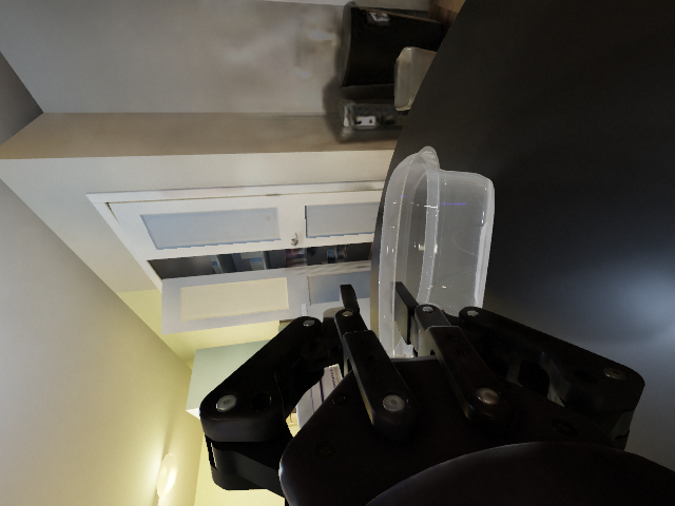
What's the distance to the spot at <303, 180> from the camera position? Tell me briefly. The depth of the spot at <303, 180> is 174.7 cm.
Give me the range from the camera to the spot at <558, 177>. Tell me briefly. The camera sees the spot at <558, 177> at a depth of 18.8 cm.
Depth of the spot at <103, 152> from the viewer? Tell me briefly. The distance from the camera to the spot at <103, 152> is 144.9 cm.
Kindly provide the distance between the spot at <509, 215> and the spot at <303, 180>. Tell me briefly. Measured in 3D, the distance from the spot at <509, 215> to the spot at <303, 180> is 162.2 cm.
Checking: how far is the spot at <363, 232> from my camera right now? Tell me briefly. The camera is separated from the spot at <363, 232> by 214.6 cm.
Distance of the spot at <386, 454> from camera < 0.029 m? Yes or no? No.
